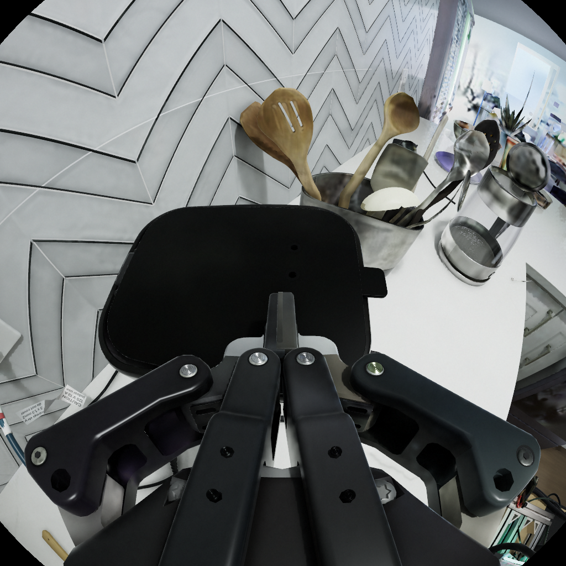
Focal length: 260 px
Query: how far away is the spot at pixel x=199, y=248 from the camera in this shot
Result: 16 cm
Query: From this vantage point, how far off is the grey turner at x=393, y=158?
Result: 35 cm
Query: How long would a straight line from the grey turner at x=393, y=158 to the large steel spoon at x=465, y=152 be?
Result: 12 cm
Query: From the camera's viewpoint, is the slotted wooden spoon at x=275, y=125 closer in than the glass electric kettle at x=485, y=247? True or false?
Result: true
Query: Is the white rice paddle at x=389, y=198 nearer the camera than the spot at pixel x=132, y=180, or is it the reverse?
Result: the spot at pixel x=132, y=180
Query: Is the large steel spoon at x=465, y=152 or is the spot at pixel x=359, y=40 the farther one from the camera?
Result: the spot at pixel x=359, y=40
